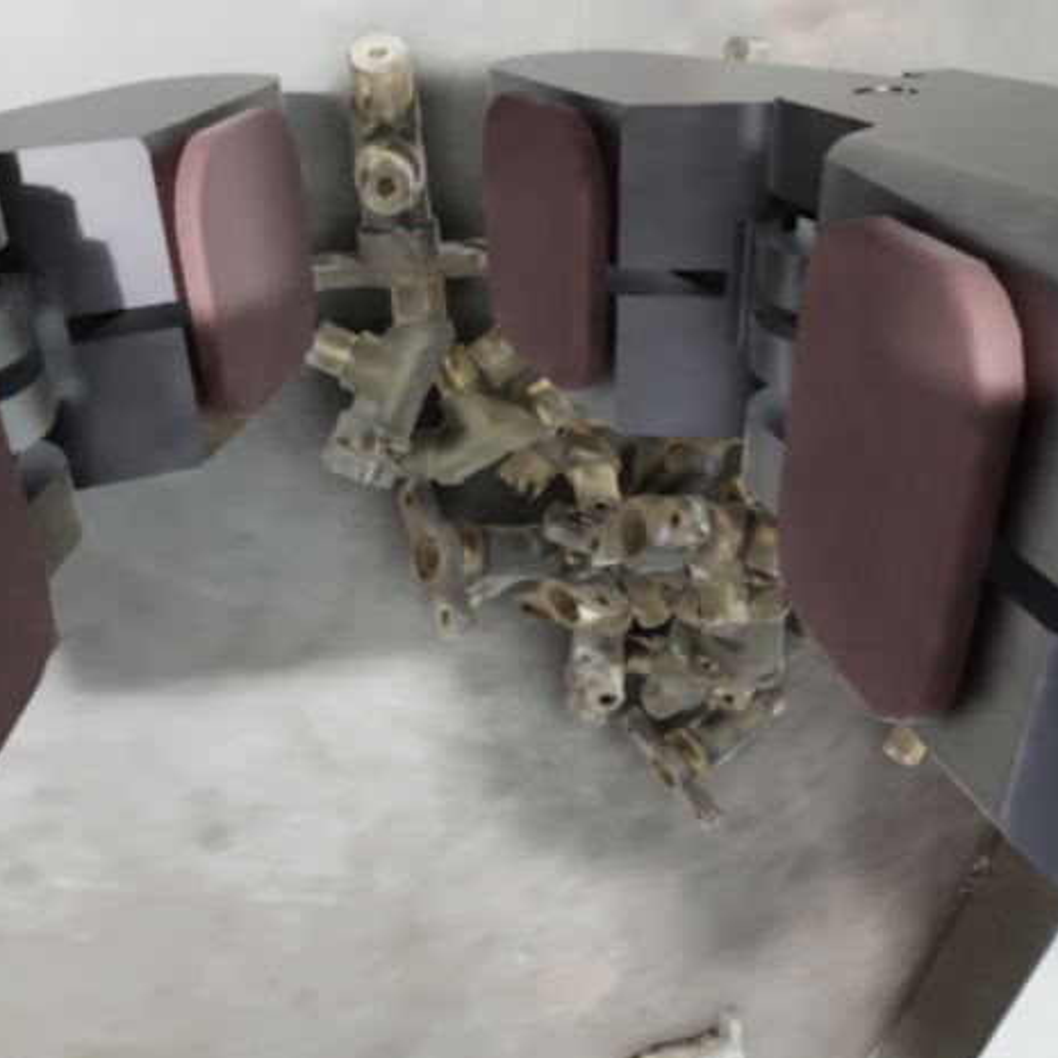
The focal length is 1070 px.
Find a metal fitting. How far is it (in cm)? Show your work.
Position in the image: (394, 98)
Opposite edges: (388, 34), (400, 286)
Apparent size = sqrt((400 - 388)^2 + (286 - 34)^2) = 252 px
Actual size ≈ 4.2 cm
Distance = focal length * actual size / apparent size = 1070 * 4.2 / 252 = 17.8 cm
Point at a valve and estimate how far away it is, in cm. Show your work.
Position in the image: (642, 533)
Opposite edges: (587, 550), (746, 563)
Apparent size = sqrt((746 - 587)^2 + (563 - 550)^2) = 160 px
Actual size ≈ 3.3 cm
Distance = focal length * actual size / apparent size = 1070 * 3.3 / 160 = 22.1 cm
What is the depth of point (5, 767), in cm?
25.5
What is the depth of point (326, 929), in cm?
31.4
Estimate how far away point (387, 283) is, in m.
0.20
